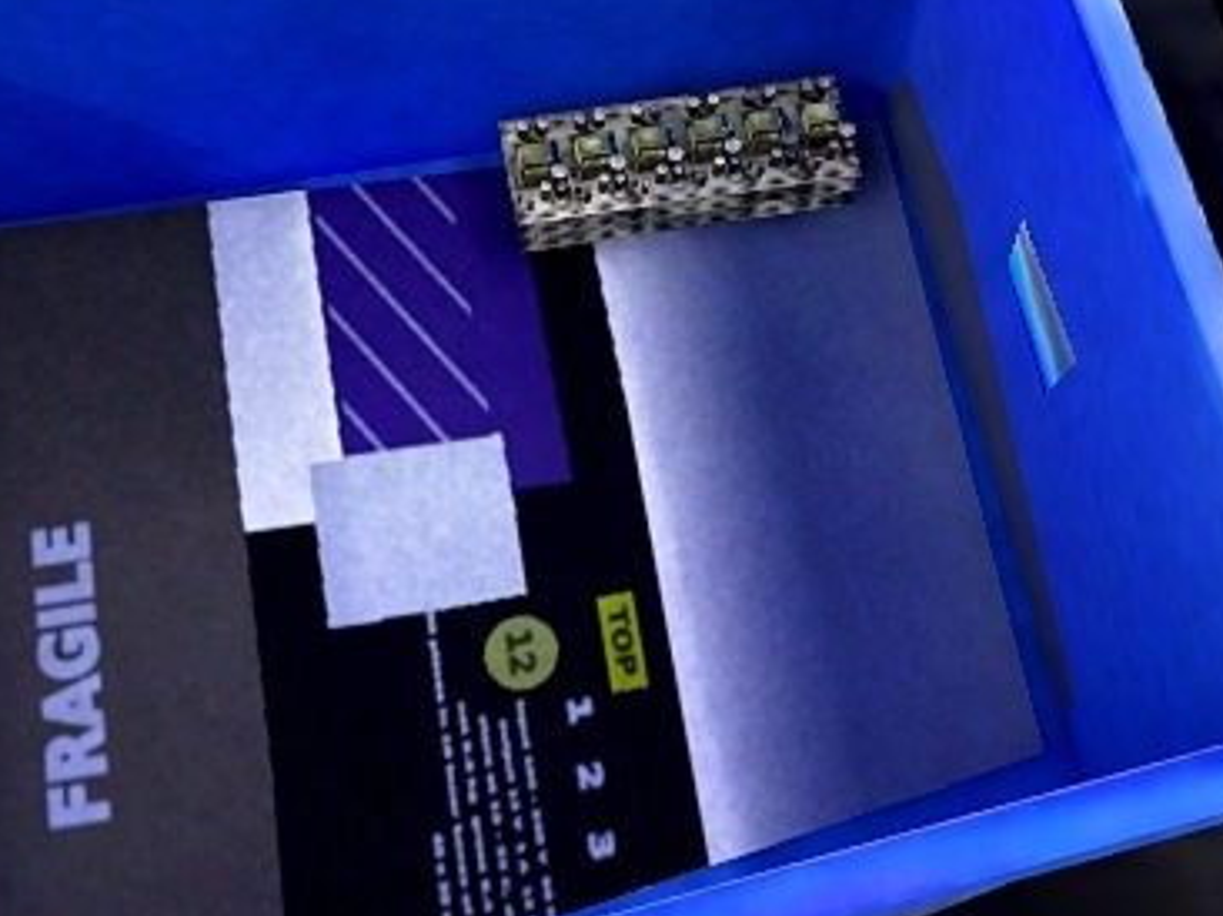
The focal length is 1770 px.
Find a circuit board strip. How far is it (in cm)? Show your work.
Pixel: (810, 122)
Opposite edges: (508, 173), (851, 123)
Apparent size = sqrt((851 - 508)^2 + (173 - 123)^2) = 347 px
Actual size: about 20.1 cm
Depth = focal length * actual size / apparent size = 1770 * 20.1 / 347 = 102.5 cm
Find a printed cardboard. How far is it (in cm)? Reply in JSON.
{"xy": [569, 559], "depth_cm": 97.3}
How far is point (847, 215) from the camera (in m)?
1.066
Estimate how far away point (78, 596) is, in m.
0.956
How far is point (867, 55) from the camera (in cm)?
105.5
